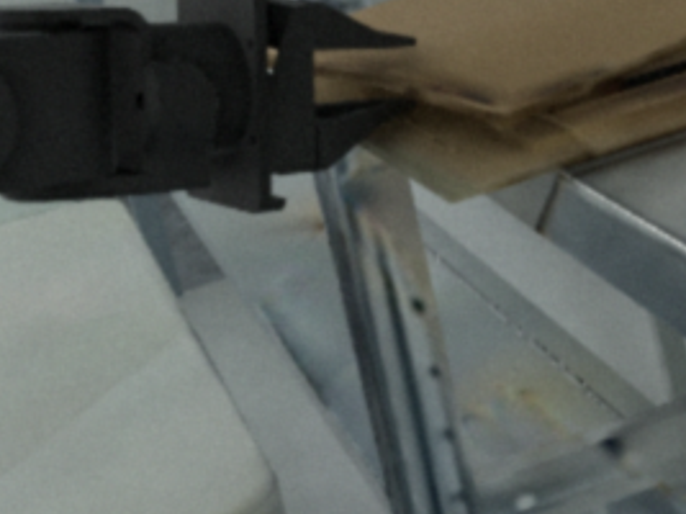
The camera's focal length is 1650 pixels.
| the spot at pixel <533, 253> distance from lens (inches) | 59.7 |
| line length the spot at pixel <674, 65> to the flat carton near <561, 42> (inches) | 2.2 |
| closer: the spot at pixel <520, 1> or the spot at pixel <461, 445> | spot at pixel <520, 1> |
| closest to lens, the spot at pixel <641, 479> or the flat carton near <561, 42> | flat carton near <561, 42> |
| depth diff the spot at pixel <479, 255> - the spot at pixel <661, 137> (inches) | 41.2 |
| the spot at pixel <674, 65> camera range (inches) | 27.9 |
